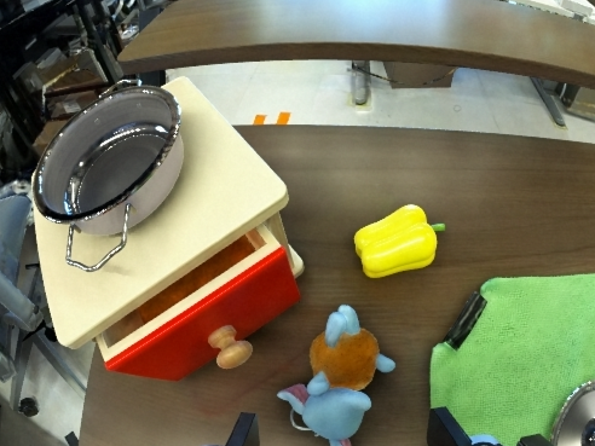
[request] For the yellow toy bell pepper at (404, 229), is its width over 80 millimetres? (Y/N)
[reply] N.
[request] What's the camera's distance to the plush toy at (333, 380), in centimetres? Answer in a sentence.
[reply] Relative to the camera, the plush toy at (333, 380) sits at a depth of 18.0 centimetres.
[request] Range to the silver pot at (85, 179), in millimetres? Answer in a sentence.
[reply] The camera is separated from the silver pot at (85, 179) by 174 millimetres.
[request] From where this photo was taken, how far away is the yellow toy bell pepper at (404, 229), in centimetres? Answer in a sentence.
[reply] The yellow toy bell pepper at (404, 229) sits 22.7 centimetres from the camera.
